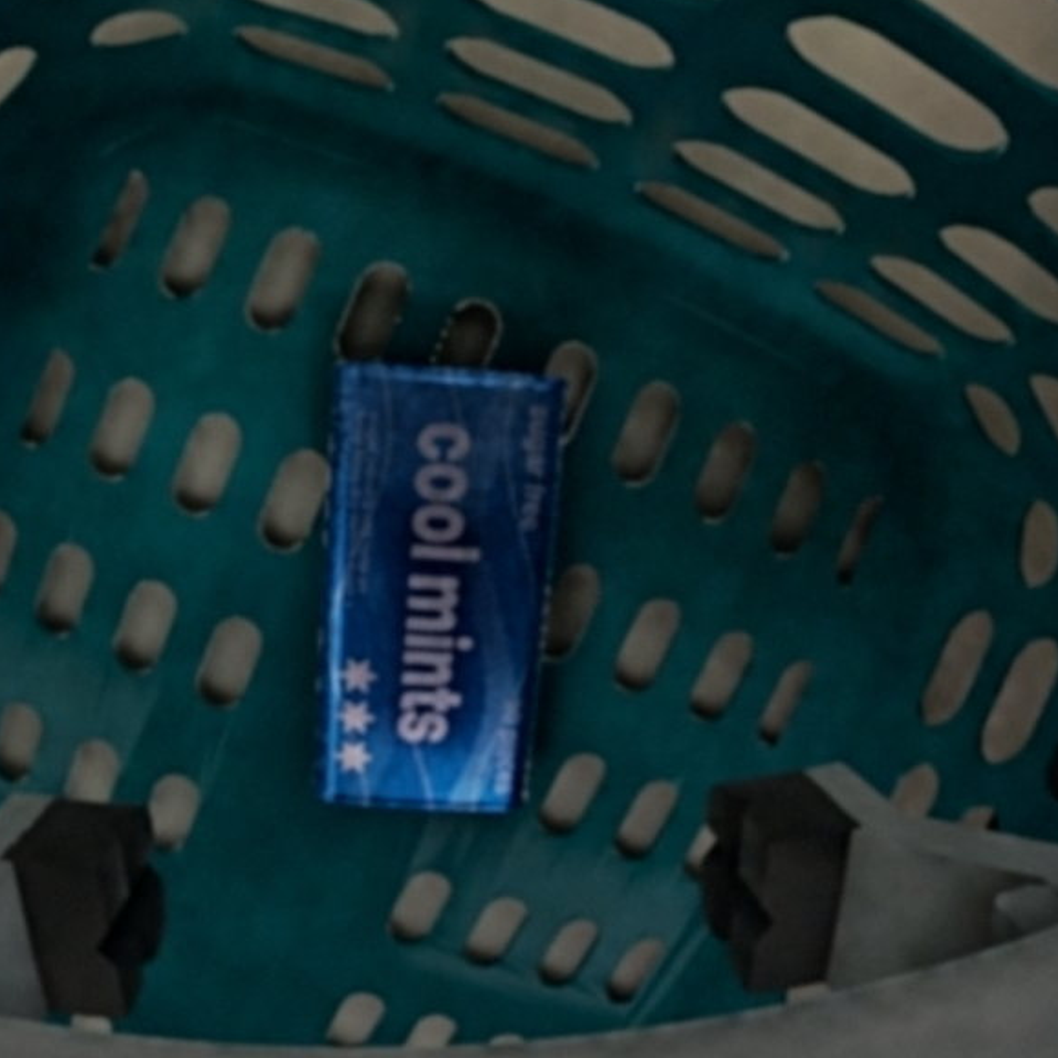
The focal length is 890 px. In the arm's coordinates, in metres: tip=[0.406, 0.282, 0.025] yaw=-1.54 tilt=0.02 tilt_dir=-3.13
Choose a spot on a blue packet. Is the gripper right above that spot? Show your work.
Blue packet: at (398, 484)
Where the gripper would land: (422, 672)
Error right in the picture ≈ -0.003 m
Error up in the picture ≈ 0.033 m
Picture right, in the arm's axes = (cos(yaw), sin(yaw)) = (cos(-1.54), sin(-1.54)) = (0.031, -1.000)
Picture up, in the arm's axes = (-sin(yaw), cos(yaw)) = (1.000, 0.031)
Move = error right · picture right + error up · picture up = -0.003 · (0.031, -1.000) + 0.033 · (1.000, 0.031) = (0.033, 0.004) m
Target = tip + move = (0.406, 0.282) + (0.033, 0.004) = (0.439, 0.286) m
Distance to move = √(0.033² + 0.004²) = 0.033 m
Lined up (within 0.02 m)? 0.033 ≥ 0.02, so no
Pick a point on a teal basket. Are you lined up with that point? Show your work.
Teal basket: at (930, 561)
Where the gripper would land: (422, 672)
Error right in the picture ≈ 0.103 m
Error up in the picture ≈ 0.011 m
Picture right, in the arm's axes = (cos(yaw), sin(yaw)) = (cos(-1.54), sin(-1.54)) = (0.031, -1.000)
Picture up, in the arm's axes = (-sin(yaw), cos(yaw)) = (1.000, 0.031)
Move = error right · picture right + error up · picture up = 0.103 · (0.031, -1.000) + 0.011 · (1.000, 0.031) = (0.014, -0.103) m
Target = tip + move = (0.406, 0.282) + (0.014, -0.103) = (0.420, 0.179) m
Distance to move = √(0.014² + (-0.103)²) = 0.104 m
Lined up (within 0.02 m)? 0.104 ≥ 0.02, so no
